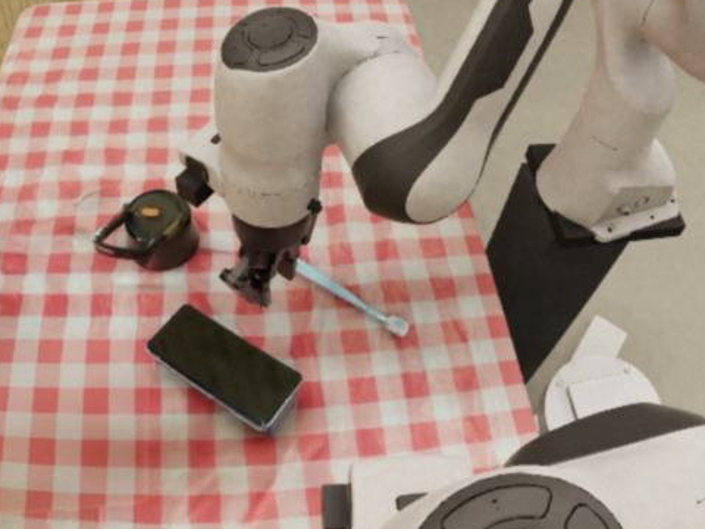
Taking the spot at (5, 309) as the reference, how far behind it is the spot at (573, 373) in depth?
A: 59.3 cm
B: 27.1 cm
B

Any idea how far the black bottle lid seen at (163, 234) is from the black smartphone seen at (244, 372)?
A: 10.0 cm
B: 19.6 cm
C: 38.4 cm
B

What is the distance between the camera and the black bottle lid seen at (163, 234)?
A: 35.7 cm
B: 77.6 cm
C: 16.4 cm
B

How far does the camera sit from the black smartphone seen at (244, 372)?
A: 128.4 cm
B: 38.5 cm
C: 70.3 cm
C

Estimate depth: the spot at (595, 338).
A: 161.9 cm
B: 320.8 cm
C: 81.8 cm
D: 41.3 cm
A

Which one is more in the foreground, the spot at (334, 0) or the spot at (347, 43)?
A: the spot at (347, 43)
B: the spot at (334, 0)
A

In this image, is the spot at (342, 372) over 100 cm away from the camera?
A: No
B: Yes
A

